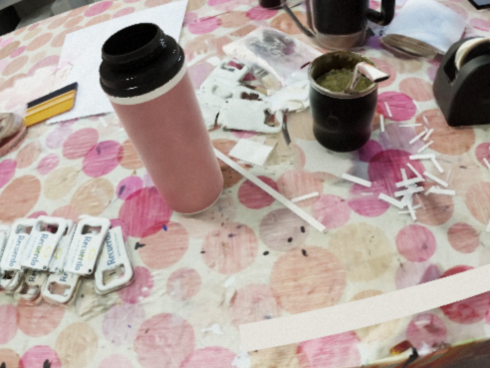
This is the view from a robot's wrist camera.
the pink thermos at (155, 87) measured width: 7.2 cm
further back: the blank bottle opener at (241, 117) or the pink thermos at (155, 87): The blank bottle opener
